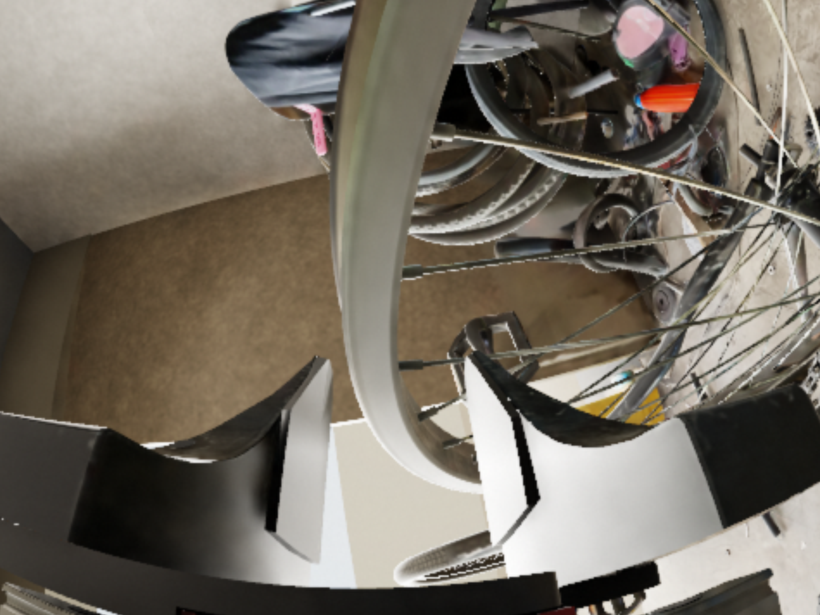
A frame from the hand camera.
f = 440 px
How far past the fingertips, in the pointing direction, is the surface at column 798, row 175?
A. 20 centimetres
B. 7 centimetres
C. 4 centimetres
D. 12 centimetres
B. 7 centimetres
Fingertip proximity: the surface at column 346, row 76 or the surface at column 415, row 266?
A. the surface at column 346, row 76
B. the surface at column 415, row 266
B. the surface at column 415, row 266
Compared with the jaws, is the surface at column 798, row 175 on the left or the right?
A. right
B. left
A. right
